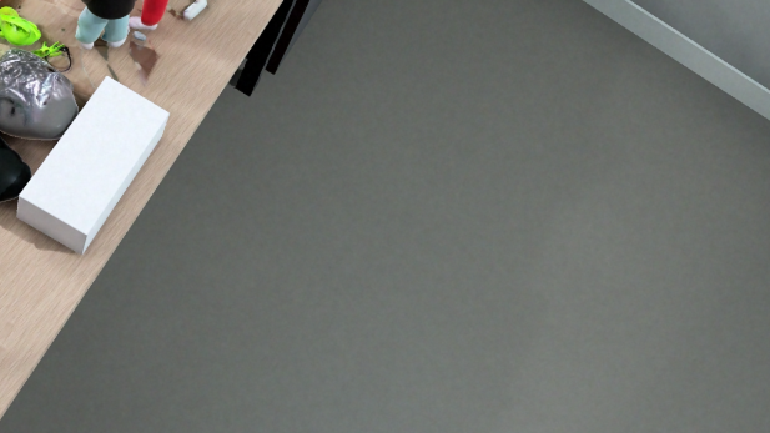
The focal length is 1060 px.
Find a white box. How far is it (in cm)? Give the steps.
Pixel: (100, 142)
Opposite edges: (45, 233), (138, 94)
Apparent size = √((138 − 45)² + (233 − 94)²) = 167 px
Actual size ≈ 23.1 cm
Distance = focal length × actual size ÷ apparent size = 1060 × 23.1 ÷ 167 = 146.6 cm
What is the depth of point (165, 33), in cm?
159.6
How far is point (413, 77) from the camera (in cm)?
264.7
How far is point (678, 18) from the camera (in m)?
2.852
